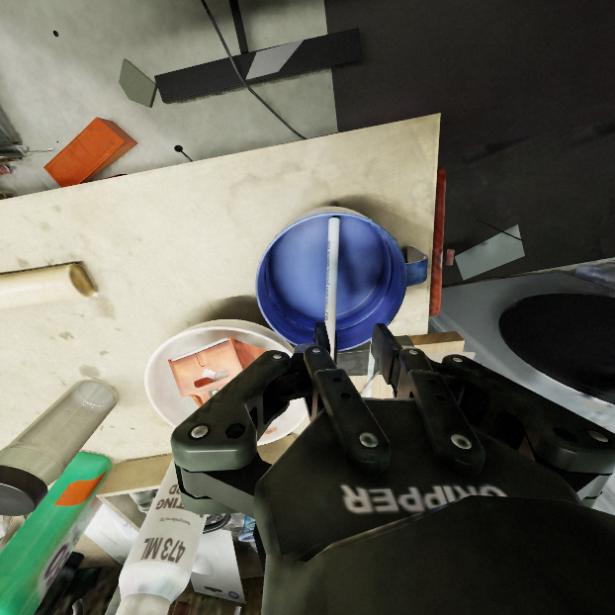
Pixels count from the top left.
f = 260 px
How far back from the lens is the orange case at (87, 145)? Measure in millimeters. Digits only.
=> 887
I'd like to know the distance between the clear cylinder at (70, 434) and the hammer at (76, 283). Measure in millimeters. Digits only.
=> 137
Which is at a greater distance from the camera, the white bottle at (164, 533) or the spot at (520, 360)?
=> spot at (520, 360)
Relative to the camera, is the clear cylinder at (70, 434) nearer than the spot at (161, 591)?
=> No.
